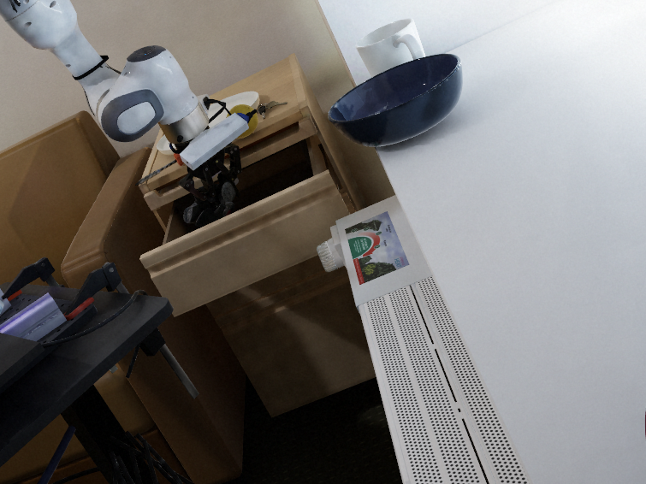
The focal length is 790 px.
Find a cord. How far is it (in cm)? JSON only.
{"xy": [103, 322], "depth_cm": 104.6}
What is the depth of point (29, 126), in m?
2.412
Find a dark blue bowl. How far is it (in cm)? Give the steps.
Position in the image: (416, 101)
Endpoints: (338, 131), (462, 75)
Apparent size = √((462 − 338)² + (131 − 75)²) = 136 px
Physical size ≈ 17.0 cm
Depth = focal length × physical size / apparent size = 790 × 17.0 / 136 = 98.8 cm
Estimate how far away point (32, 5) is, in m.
1.262
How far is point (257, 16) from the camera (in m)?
2.250
